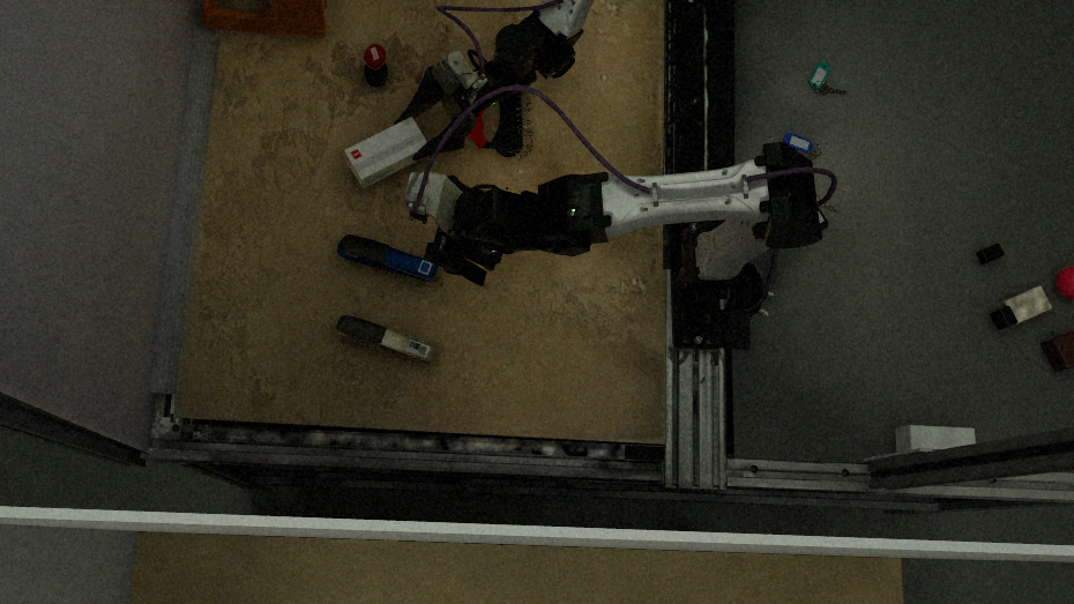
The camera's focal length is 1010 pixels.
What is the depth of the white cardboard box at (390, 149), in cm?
147.7
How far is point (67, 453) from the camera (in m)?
2.12
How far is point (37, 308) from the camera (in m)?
0.96
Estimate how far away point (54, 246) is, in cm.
100.1
